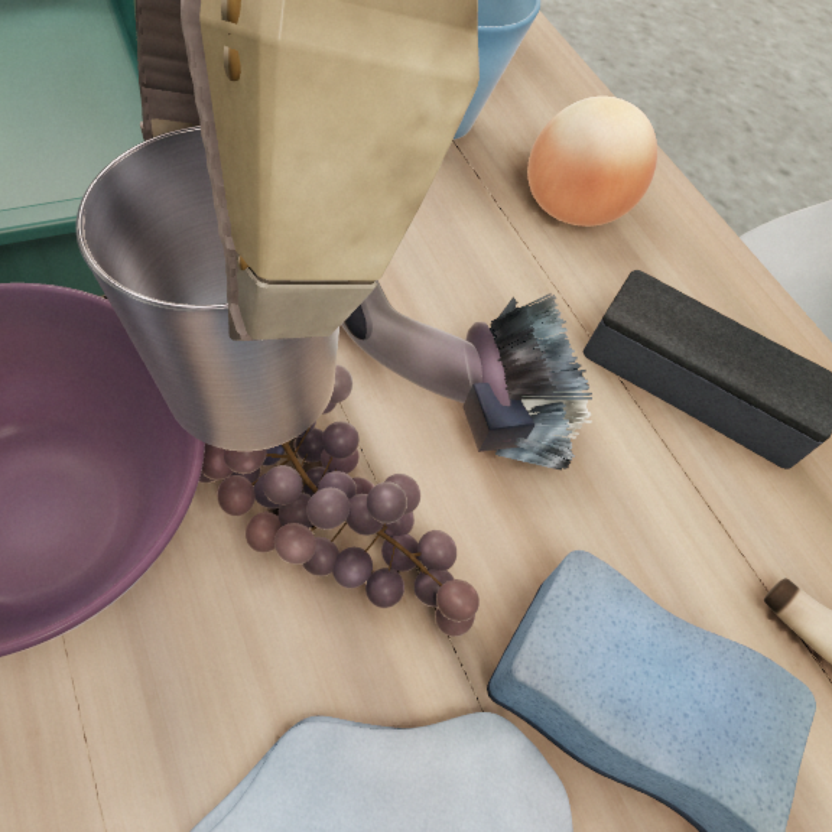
object width the dark block eraser = 5 cm
approx. length of the dark block eraser = 13 cm
the orange fruit or the grapes in front = the grapes
the blue sponge at [649, 735] → the grapes at [350, 566] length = 13 cm
farther one between the dark block eraser and the blue sponge = the dark block eraser
